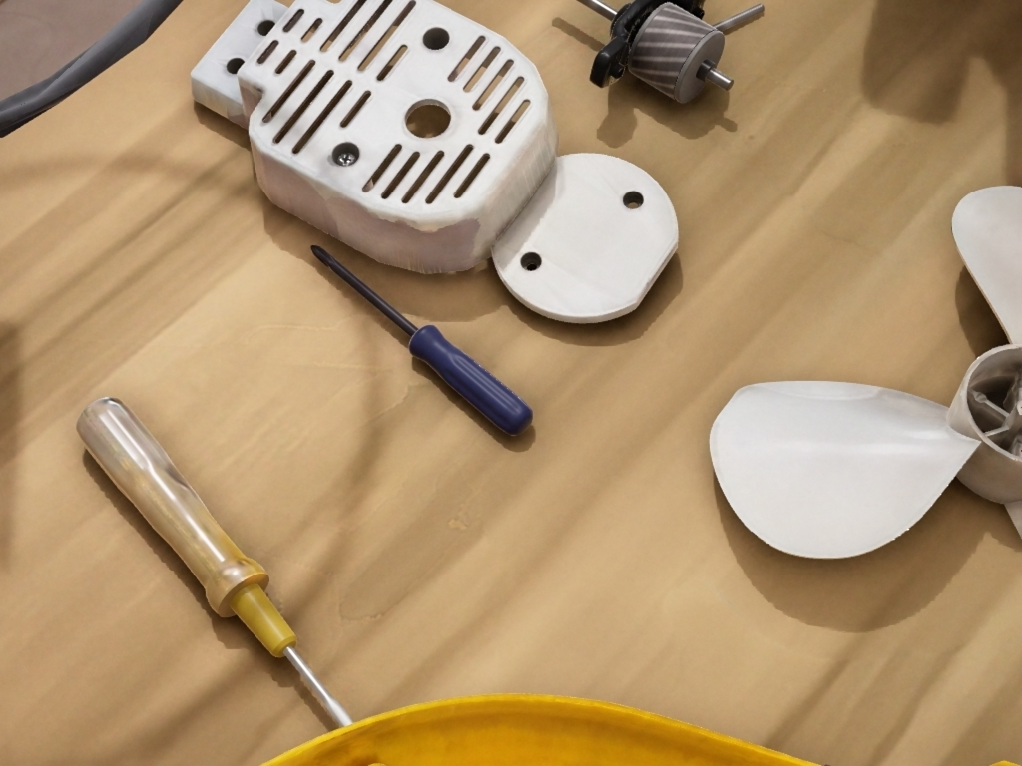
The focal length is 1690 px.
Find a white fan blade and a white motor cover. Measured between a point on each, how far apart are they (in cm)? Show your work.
White fan blade: at (799, 459), depth ≈ 44.9 cm
White motor cover: at (554, 205), depth ≈ 49.0 cm
Difference in the image plane ≈ 9.6 cm
Depth difference = 49.0 - 44.9 = 4.1 cm
Distance = √(difference in the image plane² + depth difference²) = √(9.6² + 4.1²) = 10.4 cm
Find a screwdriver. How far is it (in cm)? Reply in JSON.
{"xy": [202, 544], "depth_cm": 43.0}
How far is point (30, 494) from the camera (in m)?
0.452
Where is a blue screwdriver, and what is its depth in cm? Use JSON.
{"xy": [460, 369], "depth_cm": 46.3}
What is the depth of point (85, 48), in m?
1.752
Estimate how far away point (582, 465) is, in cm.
45.9
